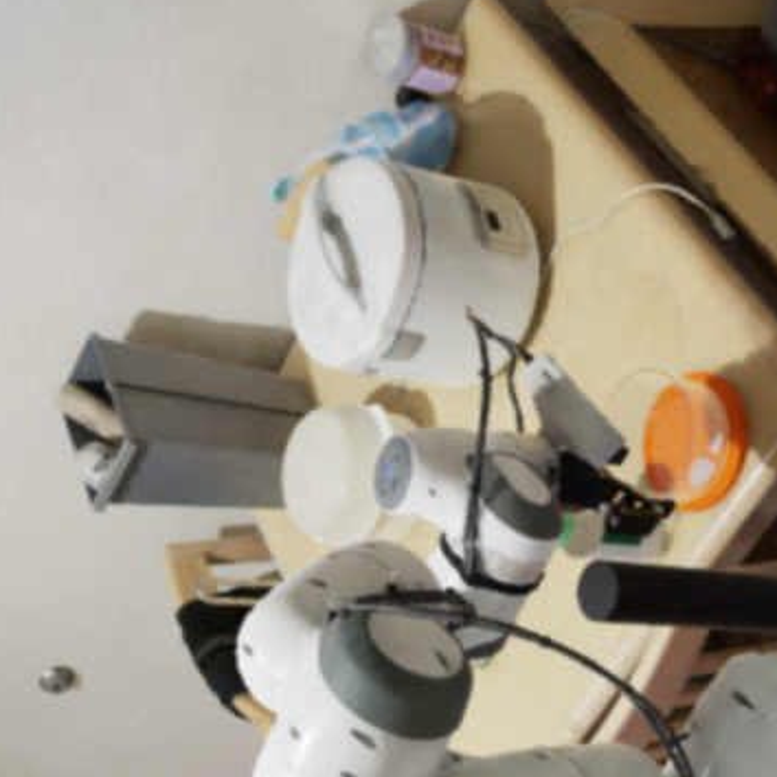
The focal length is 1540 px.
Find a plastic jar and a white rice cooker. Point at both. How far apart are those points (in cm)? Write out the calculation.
Plastic jar: at (446, 55), depth ≈ 212.0 cm
White rice cooker: at (358, 251), depth ≈ 190.3 cm
Difference in the image plane ≈ 32.1 cm
Depth difference = 212.0 − 190.3 = 21.7 cm
Straight-line distance = √(difference in the image plane² + depth difference²) = √(32.1² + 21.7²) = 38.7 cm
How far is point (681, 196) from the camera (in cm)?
191.8
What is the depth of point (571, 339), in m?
1.924
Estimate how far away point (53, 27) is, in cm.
195.2
